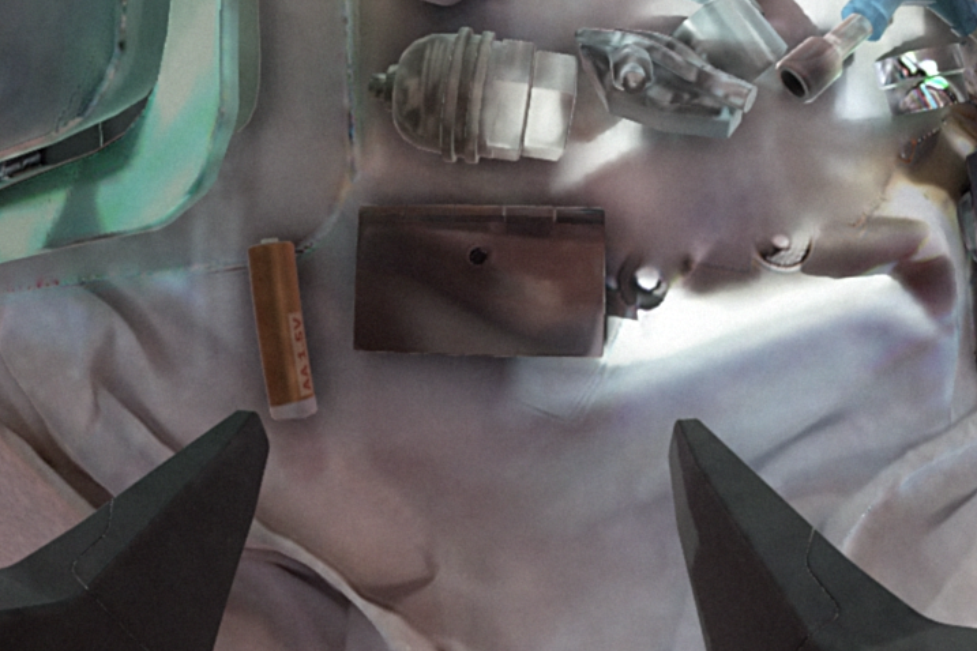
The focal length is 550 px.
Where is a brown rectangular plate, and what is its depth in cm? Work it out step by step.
Location: (424, 312)
Endpoints: (354, 278), (604, 283)
Span in the image = √((604 − 354)² + (283 − 278)²) = 250 px
True span ≈ 6.7 cm
Distance from the camera = focal length × true span ÷ span in the image = 550 × 6.7 ÷ 250 = 14.7 cm
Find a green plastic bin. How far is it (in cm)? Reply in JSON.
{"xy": [124, 188], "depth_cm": 8.6}
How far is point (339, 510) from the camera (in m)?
0.15
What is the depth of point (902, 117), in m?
0.15
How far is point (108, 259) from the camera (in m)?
0.15
